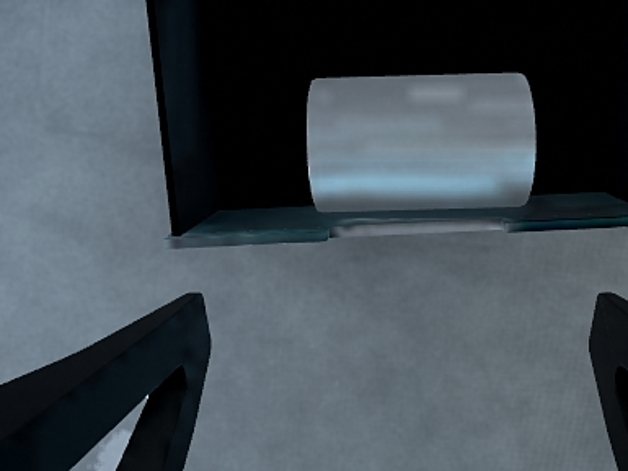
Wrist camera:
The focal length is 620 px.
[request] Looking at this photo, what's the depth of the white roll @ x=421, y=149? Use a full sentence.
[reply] Relative to the camera, the white roll @ x=421, y=149 sits at a depth of 156 mm.
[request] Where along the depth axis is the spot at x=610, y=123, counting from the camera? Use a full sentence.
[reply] The z-distance from the camera to the spot at x=610, y=123 is 176 mm.
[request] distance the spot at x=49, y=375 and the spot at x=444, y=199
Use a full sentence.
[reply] The spot at x=49, y=375 and the spot at x=444, y=199 sit about 108 mm from each other.
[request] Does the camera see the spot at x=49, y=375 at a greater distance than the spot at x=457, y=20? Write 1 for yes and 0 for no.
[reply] 0
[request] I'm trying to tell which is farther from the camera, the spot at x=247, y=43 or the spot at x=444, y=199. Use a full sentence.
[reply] Comparing how far the spot at x=247, y=43 and the spot at x=444, y=199 are from the camera, the farther is the spot at x=247, y=43.
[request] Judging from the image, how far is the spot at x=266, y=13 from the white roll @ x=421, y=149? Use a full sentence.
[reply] The vector from the spot at x=266, y=13 to the white roll @ x=421, y=149 has a length of 70 mm.
